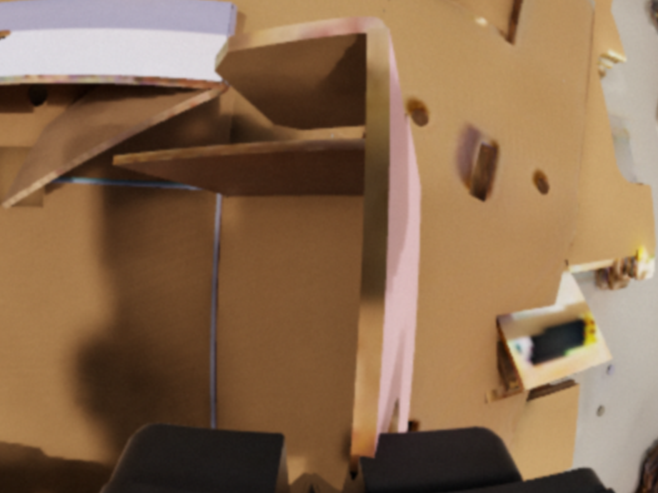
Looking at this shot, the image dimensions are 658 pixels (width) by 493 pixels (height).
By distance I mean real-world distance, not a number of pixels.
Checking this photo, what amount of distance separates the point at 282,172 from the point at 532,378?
187mm

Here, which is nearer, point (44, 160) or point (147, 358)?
point (44, 160)

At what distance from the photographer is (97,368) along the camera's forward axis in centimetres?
17.1

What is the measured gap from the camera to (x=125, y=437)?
0.569ft

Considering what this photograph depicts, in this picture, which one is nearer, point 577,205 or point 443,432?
point 443,432

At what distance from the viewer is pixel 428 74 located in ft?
0.749

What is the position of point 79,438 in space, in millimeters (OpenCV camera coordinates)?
(-127, 99, 166)

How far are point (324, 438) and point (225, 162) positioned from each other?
132 mm

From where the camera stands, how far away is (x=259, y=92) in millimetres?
67

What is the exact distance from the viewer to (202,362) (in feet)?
0.614

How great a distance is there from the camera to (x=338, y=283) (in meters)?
0.177

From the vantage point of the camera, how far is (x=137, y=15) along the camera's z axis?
0.426 feet

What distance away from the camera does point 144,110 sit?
0.116 metres

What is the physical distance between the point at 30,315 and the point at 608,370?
0.482 meters

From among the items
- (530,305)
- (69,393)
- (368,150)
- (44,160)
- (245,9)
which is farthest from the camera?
(530,305)

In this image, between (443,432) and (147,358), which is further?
(147,358)

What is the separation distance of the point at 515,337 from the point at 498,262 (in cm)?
4.7

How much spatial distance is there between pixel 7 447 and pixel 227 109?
21.5 cm

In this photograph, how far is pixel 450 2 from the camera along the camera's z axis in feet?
0.779

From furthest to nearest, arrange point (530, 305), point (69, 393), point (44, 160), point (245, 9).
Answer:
point (530, 305) > point (245, 9) > point (69, 393) > point (44, 160)

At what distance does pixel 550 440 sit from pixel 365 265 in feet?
1.034

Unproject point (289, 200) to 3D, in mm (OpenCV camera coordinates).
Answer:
(-18, -21, 184)

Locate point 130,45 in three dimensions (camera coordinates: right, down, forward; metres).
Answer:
(-0.064, -0.065, 0.111)
